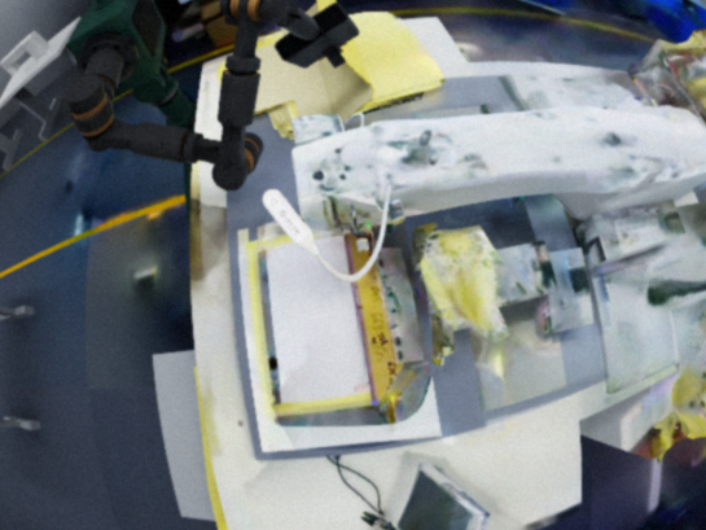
[INFO] the white sewing machine at (435, 165) distance from the display screen at (425, 522): 57.7 centimetres
[INFO] the white elongated paddle at (303, 233) distance from the orange clamp bar at (389, 302): 24.5 centimetres
[INFO] the spot at (185, 429) distance from the spot at (613, 147): 117.6 centimetres
[INFO] the spot at (240, 132) distance from the spot at (485, 332): 52.7 centimetres
